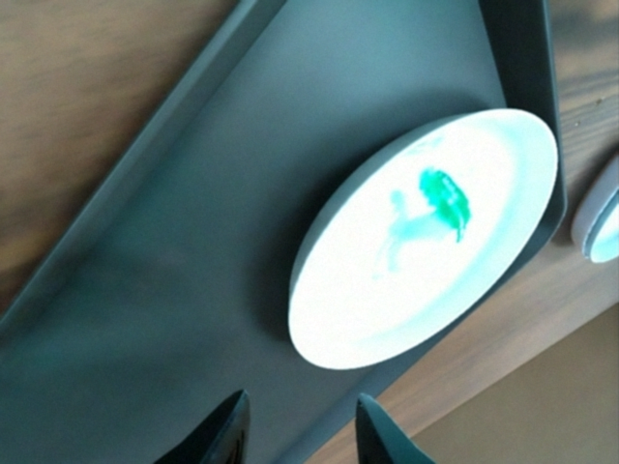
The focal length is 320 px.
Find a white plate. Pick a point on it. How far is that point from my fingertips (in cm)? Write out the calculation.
Where the fingertips would meet: at (302, 408), depth ≈ 11.4 cm
White plate: at (431, 207), depth ≈ 18.9 cm
Forward = object depth − fingertip depth = 18.9 − 11.4 = 7.5 cm
Right of the fingertips ≈ 7.4 cm
Down from the fingertips ≈ -7.7 cm
Distance = √(forward² + right² + down²) = √(7.5² + 7.4² + (-7.7)²) = 13.0 cm
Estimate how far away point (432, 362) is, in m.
0.393
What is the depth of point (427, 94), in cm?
14.8
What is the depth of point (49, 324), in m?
0.132
